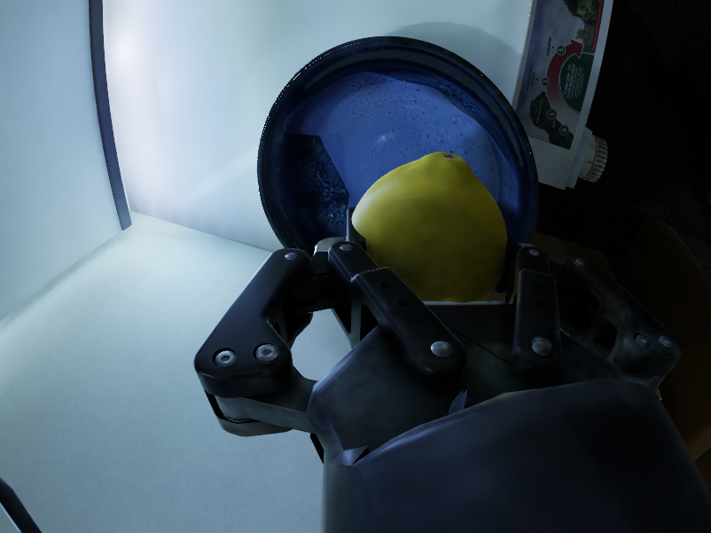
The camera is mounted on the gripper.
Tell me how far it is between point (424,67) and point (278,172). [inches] 4.8
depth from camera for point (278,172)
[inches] 9.5
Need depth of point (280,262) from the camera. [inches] 4.5
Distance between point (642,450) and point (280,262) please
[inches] 4.1
